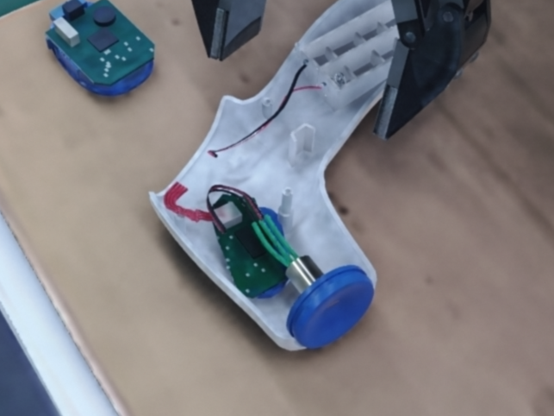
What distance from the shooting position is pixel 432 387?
1.285 feet

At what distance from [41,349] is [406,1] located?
0.541 feet

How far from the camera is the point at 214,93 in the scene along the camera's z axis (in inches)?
18.09

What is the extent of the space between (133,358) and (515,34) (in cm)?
19.6

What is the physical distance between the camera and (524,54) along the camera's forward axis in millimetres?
468

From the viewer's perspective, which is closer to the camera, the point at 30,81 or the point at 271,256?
the point at 271,256

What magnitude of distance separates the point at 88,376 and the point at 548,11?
0.748 ft

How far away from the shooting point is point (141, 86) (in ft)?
1.515

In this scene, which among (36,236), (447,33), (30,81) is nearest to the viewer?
(447,33)

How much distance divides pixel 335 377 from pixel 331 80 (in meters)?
0.110

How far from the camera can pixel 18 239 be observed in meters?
0.427

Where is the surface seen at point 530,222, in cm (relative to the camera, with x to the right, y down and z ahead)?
(8.8, 0.5, 42.6)

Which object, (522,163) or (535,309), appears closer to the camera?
(535,309)

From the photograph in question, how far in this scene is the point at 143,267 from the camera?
0.418 metres

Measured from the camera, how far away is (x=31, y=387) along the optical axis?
0.401m

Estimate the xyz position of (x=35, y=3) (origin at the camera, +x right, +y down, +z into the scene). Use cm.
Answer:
(-9.7, -8.2, 48.7)

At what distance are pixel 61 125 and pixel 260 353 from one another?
12.0 cm

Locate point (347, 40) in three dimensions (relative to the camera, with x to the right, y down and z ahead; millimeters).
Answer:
(27, -64, 465)

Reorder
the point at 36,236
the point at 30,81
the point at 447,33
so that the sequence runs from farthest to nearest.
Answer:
the point at 30,81 → the point at 36,236 → the point at 447,33

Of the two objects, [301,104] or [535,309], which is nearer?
[535,309]

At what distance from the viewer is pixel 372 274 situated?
0.395m

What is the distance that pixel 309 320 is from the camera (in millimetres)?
376
